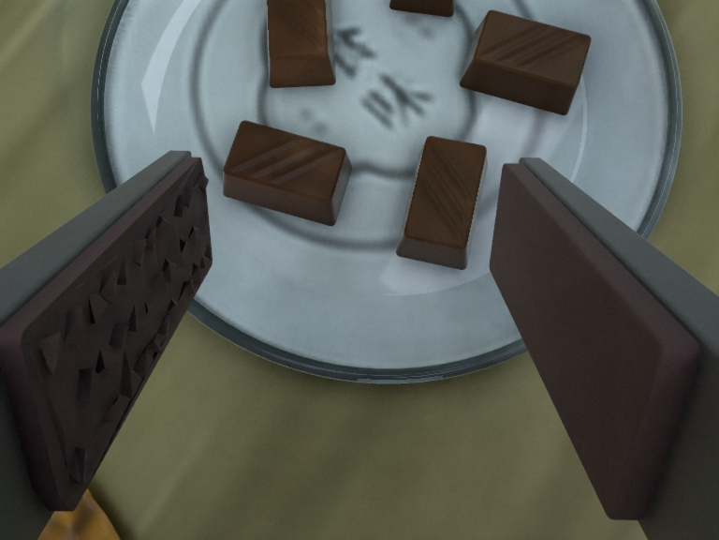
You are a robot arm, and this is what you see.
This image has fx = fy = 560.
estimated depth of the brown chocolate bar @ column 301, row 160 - 16.3 cm
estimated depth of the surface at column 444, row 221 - 15.8 cm
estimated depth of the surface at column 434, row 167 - 16.3 cm
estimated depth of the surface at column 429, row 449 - 16.8 cm
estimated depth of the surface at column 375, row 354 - 16.1 cm
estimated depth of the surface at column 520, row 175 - 8.4 cm
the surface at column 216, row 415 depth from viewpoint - 17.0 cm
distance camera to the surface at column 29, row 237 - 18.1 cm
